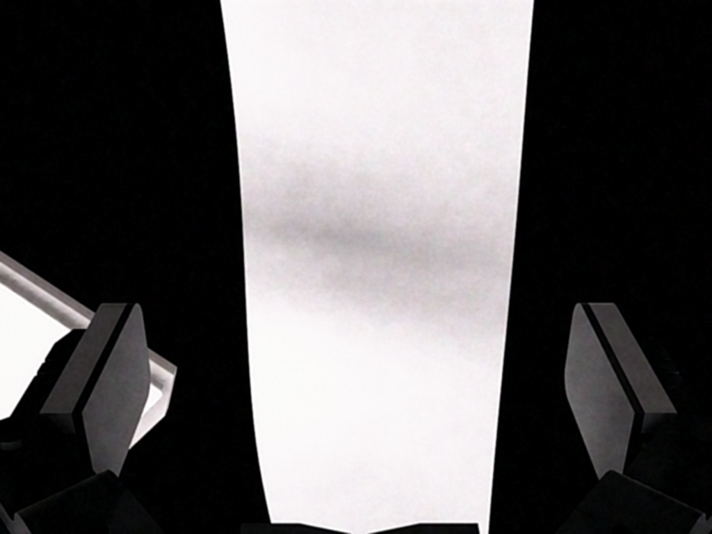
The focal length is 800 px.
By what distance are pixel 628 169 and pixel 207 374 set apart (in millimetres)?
122

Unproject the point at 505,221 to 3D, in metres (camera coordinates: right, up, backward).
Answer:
(0.036, 0.011, -0.194)

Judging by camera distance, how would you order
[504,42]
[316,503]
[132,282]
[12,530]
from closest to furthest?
[12,530]
[504,42]
[132,282]
[316,503]

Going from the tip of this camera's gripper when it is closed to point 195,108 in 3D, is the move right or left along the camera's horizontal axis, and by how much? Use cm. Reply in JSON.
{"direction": "left", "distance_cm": 3.8}

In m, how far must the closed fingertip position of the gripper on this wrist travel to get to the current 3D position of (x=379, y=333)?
0.044

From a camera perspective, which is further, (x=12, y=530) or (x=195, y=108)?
(x=195, y=108)

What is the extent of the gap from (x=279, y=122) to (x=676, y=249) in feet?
0.334

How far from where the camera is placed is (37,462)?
0.369ft

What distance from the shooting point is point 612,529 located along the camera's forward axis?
9.5 centimetres

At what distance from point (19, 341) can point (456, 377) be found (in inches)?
4.53

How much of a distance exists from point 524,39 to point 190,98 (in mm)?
76

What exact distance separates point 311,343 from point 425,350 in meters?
0.030

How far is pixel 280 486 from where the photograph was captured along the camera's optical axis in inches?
9.31

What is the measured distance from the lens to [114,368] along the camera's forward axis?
0.461 feet

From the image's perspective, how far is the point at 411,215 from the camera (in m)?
0.194

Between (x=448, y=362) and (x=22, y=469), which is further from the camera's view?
(x=448, y=362)

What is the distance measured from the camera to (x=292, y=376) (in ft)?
0.713

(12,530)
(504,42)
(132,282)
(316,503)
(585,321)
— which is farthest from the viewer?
(316,503)

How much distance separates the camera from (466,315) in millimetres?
207

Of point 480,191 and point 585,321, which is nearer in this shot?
point 585,321

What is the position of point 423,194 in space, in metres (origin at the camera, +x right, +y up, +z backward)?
(0.016, 0.017, -0.191)

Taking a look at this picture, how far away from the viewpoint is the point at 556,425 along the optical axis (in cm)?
22.5

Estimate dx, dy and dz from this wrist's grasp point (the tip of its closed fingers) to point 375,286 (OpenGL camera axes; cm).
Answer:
(0.4, 0.8, -3.6)

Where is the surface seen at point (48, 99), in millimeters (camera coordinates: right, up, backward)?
(-71, 39, -186)

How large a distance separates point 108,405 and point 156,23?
87mm

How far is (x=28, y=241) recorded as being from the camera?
8.03 inches

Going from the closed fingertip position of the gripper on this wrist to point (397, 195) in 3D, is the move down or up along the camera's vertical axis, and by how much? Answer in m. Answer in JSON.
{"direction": "up", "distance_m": 0.030}
